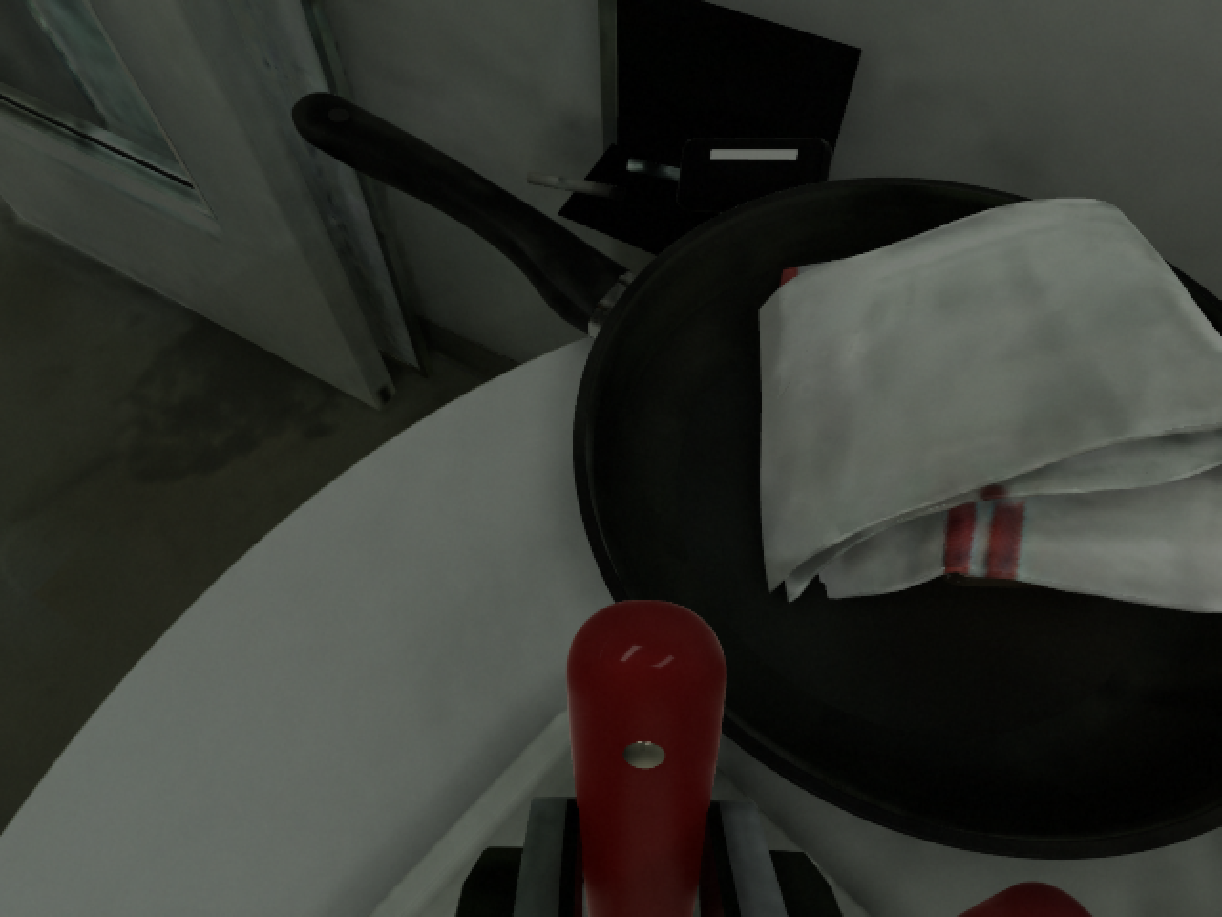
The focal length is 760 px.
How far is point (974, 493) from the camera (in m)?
0.274
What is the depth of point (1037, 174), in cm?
53.9
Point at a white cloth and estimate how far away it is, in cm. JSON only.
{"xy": [1043, 344], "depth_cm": 29.1}
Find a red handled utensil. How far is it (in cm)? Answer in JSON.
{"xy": [631, 719], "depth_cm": 8.0}
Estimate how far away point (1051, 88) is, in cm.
49.2
